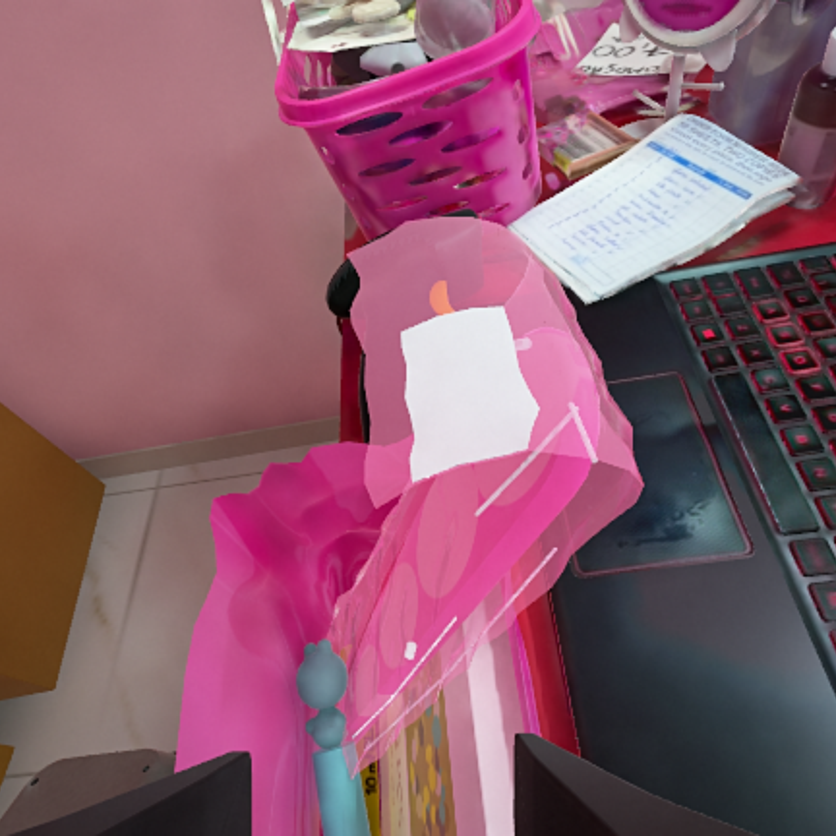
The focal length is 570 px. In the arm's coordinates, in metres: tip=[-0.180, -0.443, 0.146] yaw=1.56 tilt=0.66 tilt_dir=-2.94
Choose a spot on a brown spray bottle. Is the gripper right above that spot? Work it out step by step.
Brown spray bottle: at (835, 124)
Going straight down, the gripper lands at: (457, 811)
Error right in the image: about 0.231 m
Error up in the image: about 0.344 m
Image right, in the arm's axes = (cos(yaw), sin(yaw)) = (cos(1.56), sin(1.56)) = (0.011, 1.000)
Image up, in the arm's axes = (-sin(yaw), cos(yaw)) = (-1.000, 0.011)
Move = error right * image right + error up * image up = 0.231 * (0.011, 1.000) + 0.344 * (-1.000, 0.011) = (-0.341, 0.235) m
New position = tip + move = (-0.180, -0.443) + (-0.341, 0.235) = (-0.521, -0.208) m
Distance to move = sqrt((-0.341)^2 + 0.235^2) = 0.414 m
Lined up (within 0.02 m)? 0.414 >= 0.02, so no
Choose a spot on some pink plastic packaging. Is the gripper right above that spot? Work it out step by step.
Pink plastic packaging: at (484, 389)
Going straight down, the gripper lands at: (457, 811)
Error right in the image: about 0.019 m
Error up in the image: about 0.049 m
Image right, in the arm's axes = (cos(yaw), sin(yaw)) = (cos(1.56), sin(1.56)) = (0.011, 1.000)
Image up, in the arm's axes = (-sin(yaw), cos(yaw)) = (-1.000, 0.011)
Move = error right * image right + error up * image up = 0.019 * (0.011, 1.000) + 0.049 * (-1.000, 0.011) = (-0.049, 0.020) m
New position = tip + move = (-0.180, -0.443) + (-0.049, 0.020) = (-0.229, -0.423) m
Distance to move = sqrt((-0.049)^2 + 0.020^2) = 0.053 m
Lined up (within 0.02 m)? 0.053 >= 0.02, so no
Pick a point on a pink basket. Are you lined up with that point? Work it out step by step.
Pink basket: at (517, 26)
Going straight down, the gripper lands at: (457, 811)
Error right in the image: about 0.044 m
Error up in the image: about 0.347 m
Image right, in the arm's axes = (cos(yaw), sin(yaw)) = (cos(1.56), sin(1.56)) = (0.011, 1.000)
Image up, in the arm's axes = (-sin(yaw), cos(yaw)) = (-1.000, 0.011)
Move = error right * image right + error up * image up = 0.044 * (0.011, 1.000) + 0.347 * (-1.000, 0.011) = (-0.347, 0.048) m
New position = tip + move = (-0.180, -0.443) + (-0.347, 0.048) = (-0.527, -0.395) m
Distance to move = sqrt((-0.347)^2 + 0.048^2) = 0.350 m
Lined up (within 0.02 m)? 0.350 >= 0.02, so no
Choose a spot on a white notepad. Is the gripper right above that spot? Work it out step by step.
White notepad: at (643, 217)
Going straight down, the gripper lands at: (457, 811)
Error right in the image: about 0.119 m
Error up in the image: about 0.325 m
Image right, in the arm's axes = (cos(yaw), sin(yaw)) = (cos(1.56), sin(1.56)) = (0.011, 1.000)
Image up, in the arm's axes = (-sin(yaw), cos(yaw)) = (-1.000, 0.011)
Move = error right * image right + error up * image up = 0.119 * (0.011, 1.000) + 0.325 * (-1.000, 0.011) = (-0.324, 0.123) m
New position = tip + move = (-0.180, -0.443) + (-0.324, 0.123) = (-0.504, -0.320) m
Distance to move = sqrt((-0.324)^2 + 0.123^2) = 0.347 m
Lined up (within 0.02 m)? 0.347 >= 0.02, so no
